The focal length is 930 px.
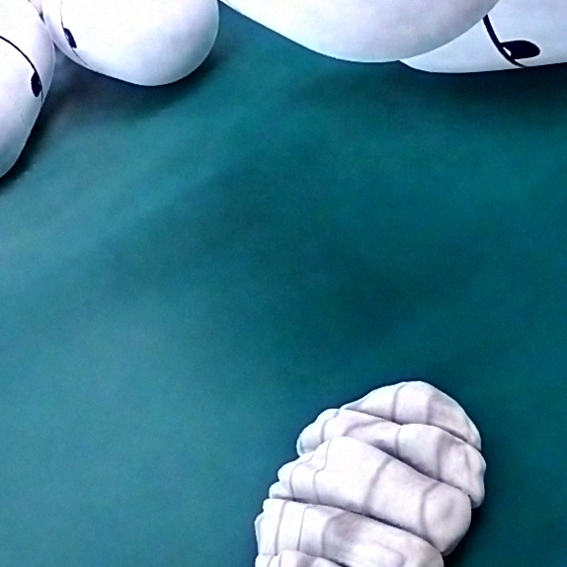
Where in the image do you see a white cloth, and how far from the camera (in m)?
[343, 537], 0.178 m

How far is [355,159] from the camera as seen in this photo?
322mm

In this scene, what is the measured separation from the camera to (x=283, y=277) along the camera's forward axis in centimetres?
28.5

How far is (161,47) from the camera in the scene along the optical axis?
16.21 inches

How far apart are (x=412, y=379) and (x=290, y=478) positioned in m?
0.05

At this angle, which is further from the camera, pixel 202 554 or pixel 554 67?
pixel 554 67

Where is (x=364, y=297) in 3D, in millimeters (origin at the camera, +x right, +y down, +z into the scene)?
(22, 4, 261)

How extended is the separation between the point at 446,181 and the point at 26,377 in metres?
0.15

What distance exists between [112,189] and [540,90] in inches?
6.97

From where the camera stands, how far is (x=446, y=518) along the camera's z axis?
0.589ft

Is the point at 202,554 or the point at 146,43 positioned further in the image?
the point at 146,43

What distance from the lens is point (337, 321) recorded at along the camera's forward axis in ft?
0.85

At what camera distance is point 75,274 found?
13.44 inches

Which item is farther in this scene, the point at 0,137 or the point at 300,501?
the point at 0,137

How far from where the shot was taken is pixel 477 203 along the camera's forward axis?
0.27 m

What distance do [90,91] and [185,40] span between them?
0.321 ft

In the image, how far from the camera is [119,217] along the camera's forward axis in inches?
14.26

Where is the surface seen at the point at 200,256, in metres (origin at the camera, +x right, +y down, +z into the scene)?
(-0.028, -0.009, 0.315)
